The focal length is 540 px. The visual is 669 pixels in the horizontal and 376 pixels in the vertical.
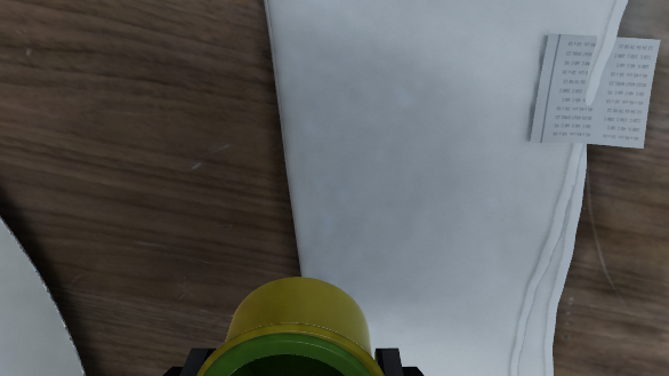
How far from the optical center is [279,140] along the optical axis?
0.877ft

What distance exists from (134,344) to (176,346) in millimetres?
24

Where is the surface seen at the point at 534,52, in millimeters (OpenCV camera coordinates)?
(90, -61, 242)

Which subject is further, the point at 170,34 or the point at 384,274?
the point at 384,274

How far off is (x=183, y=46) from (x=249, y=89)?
0.036 meters

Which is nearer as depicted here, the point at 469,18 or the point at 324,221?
the point at 469,18

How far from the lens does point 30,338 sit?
30.2 cm

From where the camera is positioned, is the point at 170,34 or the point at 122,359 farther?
the point at 122,359

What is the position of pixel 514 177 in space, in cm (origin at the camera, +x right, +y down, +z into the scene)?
(8.7, -0.5, 26.3)

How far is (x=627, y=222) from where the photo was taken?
27.6 cm

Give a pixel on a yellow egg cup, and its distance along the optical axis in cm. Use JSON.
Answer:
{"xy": [306, 297], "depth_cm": 16.0}

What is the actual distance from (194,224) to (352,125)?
0.099 metres

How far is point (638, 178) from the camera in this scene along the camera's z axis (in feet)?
0.878

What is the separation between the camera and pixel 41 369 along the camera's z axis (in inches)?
12.13

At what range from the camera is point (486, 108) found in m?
0.252

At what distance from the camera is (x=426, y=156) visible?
0.262m

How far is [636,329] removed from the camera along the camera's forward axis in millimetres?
297

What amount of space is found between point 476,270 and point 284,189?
0.108 metres
